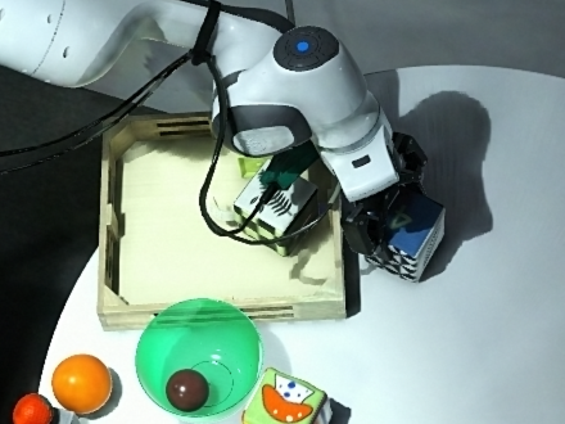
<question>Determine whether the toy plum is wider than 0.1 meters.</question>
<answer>Nope.</answer>
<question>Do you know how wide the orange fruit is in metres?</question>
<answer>0.07 meters.</answer>
